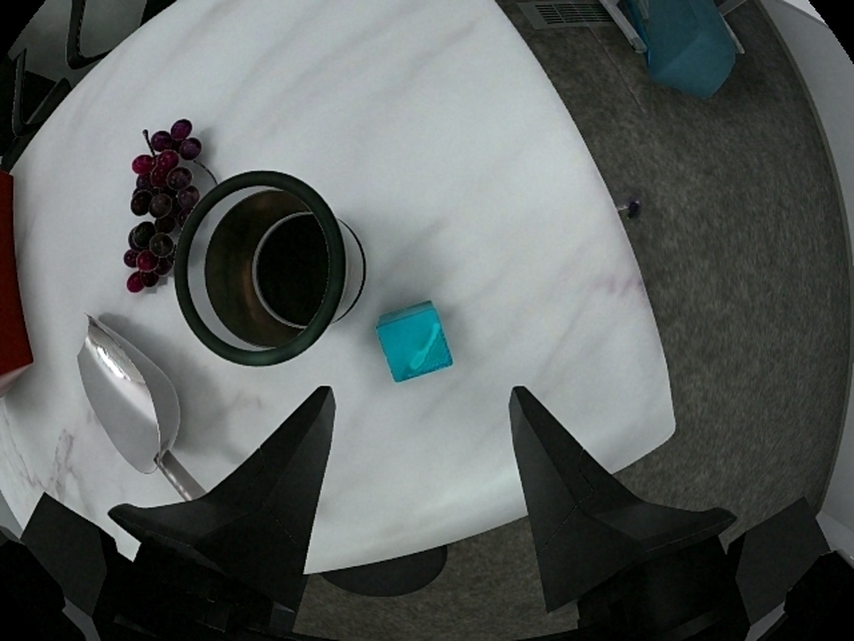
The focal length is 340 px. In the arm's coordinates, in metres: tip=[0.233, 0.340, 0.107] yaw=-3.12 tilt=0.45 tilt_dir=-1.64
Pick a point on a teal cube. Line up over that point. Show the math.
Teal cube: pixel (416, 341)
Going straight down, the gripper lands at: (417, 344)
Offset right in the picture ≈ 0.000 m
Offset up in the picture ≈ 0.002 m
Picture right, in the arm's axes = (cos(yaw), sin(yaw)) = (cos(-3.12), sin(-3.12)) = (-1.000, -0.022)
Picture up, in the arm's axes = (-sin(yaw), cos(yaw)) = (0.022, -1.000)
Move = offset right * picture right + offset up * picture up = 0.000 * (-1.000, -0.022) + 0.002 * (0.022, -1.000) = (0.000, -0.002) m
Goal = tip + move = (0.233, 0.340) + (0.000, -0.002) = (0.233, 0.338) m
Length of the move = sqrt(0.000^2 + (-0.002)^2) = 0.002 m
Already lined up (within 0.02 m)? 0.002 < 0.02, so yes
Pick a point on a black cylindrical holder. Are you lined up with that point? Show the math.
Black cylindrical holder: pixel (270, 249)
Going straight down, the gripper lands at: (417, 344)
Offset right in the picture ≈ -0.107 m
Offset up in the picture ≈ 0.063 m
Picture right, in the arm's axes = (cos(yaw), sin(yaw)) = (cos(-3.12), sin(-3.12)) = (-1.000, -0.022)
Picture up, in the arm's axes = (-sin(yaw), cos(yaw)) = (0.022, -1.000)
Move = offset right * picture right + offset up * picture up = -0.107 * (-1.000, -0.022) + 0.063 * (0.022, -1.000) = (0.108, -0.061) m
Goal = tip + move = (0.233, 0.340) + (0.108, -0.061) = (0.341, 0.279) m
Length of the move = sqrt(0.108^2 + (-0.061)^2) = 0.124 m
Lined up (within 0.02 m)? 0.124 >= 0.02, so no
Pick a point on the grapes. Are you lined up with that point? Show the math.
Grapes: pixel (150, 253)
Going straight down, the gripper lands at: (417, 344)
Offset right in the picture ≈ -0.200 m
Offset up in the picture ≈ 0.065 m
Picture right, in the arm's axes = (cos(yaw), sin(yaw)) = (cos(-3.12), sin(-3.12)) = (-1.000, -0.022)
Picture up, in the arm's axes = (-sin(yaw), cos(yaw)) = (0.022, -1.000)
Move = offset right * picture right + offset up * picture up = -0.200 * (-1.000, -0.022) + 0.065 * (0.022, -1.000) = (0.201, -0.061) m
Goal = tip + move = (0.233, 0.340) + (0.201, -0.061) = (0.434, 0.279) m
Length of the move = sqrt(0.201^2 + (-0.061)^2) = 0.210 m
Lined up (within 0.02 m)? 0.210 >= 0.02, so no
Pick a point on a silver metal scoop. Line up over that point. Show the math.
Silver metal scoop: pixel (135, 399)
Going straight down, the gripper lands at: (417, 344)
Offset right in the picture ≈ -0.270 m
Offset up in the picture ≈ -0.064 m
Picture right, in the arm's axes = (cos(yaw), sin(yaw)) = (cos(-3.12), sin(-3.12)) = (-1.000, -0.022)
Picture up, in the arm's axes = (-sin(yaw), cos(yaw)) = (0.022, -1.000)
Move = offset right * picture right + offset up * picture up = -0.270 * (-1.000, -0.022) + (-0.064) * (0.022, -1.000) = (0.269, 0.070) m
Goal = tip + move = (0.233, 0.340) + (0.269, 0.070) = (0.502, 0.410) m
Length of the move = sqrt(0.269^2 + 0.070^2) = 0.278 m
Already lined up (within 0.02 m)? 0.278 >= 0.02, so no
